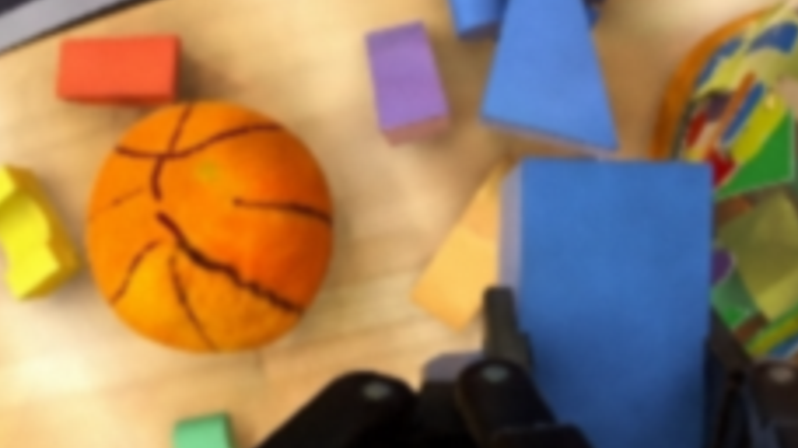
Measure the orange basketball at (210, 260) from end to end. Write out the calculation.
Actual size ≈ 13.0 cm
Opposite edges: (210, 102), (210, 353)
Size in the image = 353 - 102 = 251 px
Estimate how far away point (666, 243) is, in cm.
14.2
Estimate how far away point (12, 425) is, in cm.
45.8
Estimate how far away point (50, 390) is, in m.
0.460
